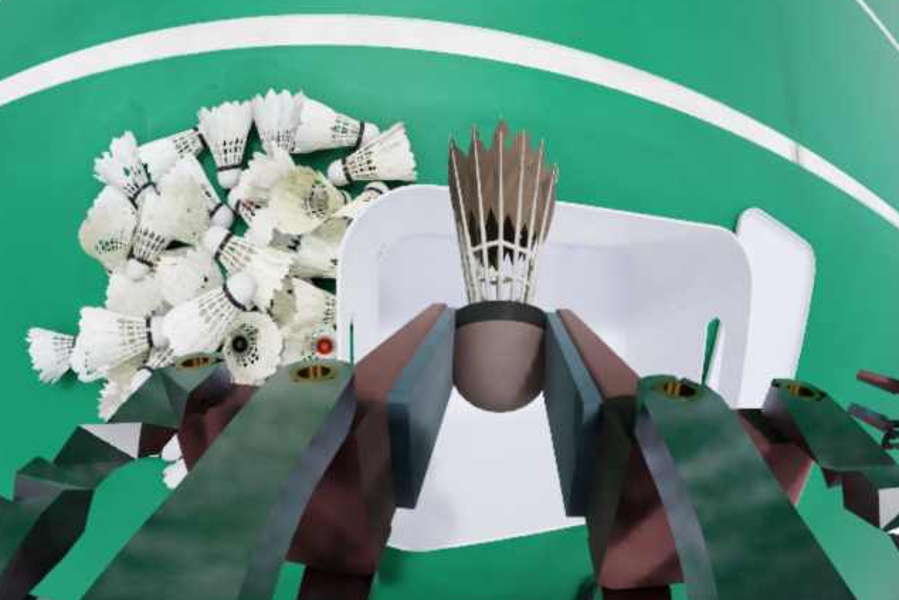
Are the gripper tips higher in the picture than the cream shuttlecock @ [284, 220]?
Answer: no
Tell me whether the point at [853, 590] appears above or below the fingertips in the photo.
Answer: below
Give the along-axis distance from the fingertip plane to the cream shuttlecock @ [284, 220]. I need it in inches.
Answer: approximately 9.0 in
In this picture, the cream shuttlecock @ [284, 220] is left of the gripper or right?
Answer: left
